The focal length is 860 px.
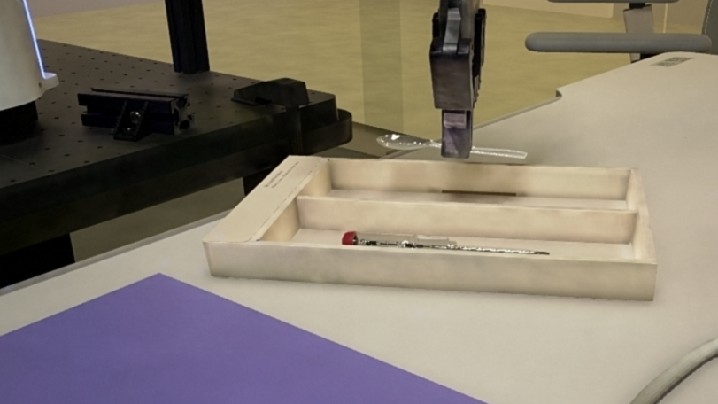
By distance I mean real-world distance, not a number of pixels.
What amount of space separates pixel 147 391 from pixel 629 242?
33.8cm

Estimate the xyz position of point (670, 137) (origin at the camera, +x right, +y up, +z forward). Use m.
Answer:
(0.309, 0.064, 0.834)

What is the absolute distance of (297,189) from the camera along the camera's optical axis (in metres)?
0.66

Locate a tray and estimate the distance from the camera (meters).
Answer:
(411, 194), 0.709 meters

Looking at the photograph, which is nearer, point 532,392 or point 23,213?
point 532,392

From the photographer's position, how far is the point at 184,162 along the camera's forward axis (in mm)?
766

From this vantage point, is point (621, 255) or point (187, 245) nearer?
point (621, 255)

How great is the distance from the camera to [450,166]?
698mm

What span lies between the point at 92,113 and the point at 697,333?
574mm

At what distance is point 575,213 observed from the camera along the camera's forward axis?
591mm

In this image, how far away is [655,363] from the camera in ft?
1.46

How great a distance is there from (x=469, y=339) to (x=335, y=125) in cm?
44.4

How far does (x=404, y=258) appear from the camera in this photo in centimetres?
53.8

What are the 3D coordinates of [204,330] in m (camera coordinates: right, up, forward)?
(-0.089, -0.075, 0.505)

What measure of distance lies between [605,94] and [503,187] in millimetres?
382

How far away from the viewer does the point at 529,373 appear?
0.45 metres

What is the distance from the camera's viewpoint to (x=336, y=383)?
443mm

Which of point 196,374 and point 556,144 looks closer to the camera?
point 196,374
